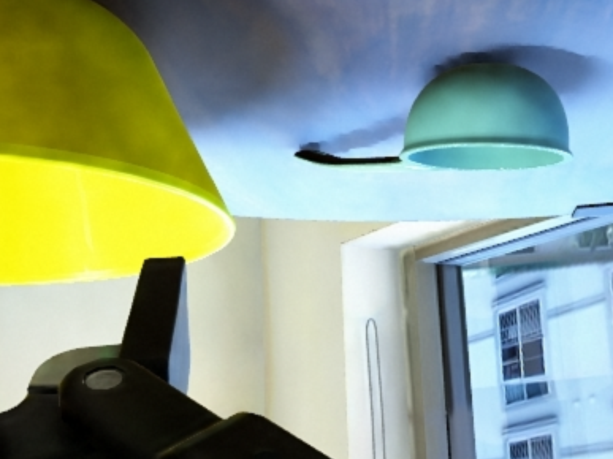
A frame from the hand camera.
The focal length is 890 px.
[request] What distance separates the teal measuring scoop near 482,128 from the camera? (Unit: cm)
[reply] About 30.3 centimetres.
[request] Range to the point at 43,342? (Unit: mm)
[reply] About 1604 millimetres.
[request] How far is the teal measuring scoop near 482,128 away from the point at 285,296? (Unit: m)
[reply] About 1.478 metres.
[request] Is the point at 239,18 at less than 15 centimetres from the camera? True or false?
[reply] False.
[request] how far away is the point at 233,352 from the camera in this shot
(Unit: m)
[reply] About 1.792 metres.
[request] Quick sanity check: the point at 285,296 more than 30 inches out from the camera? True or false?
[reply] True.
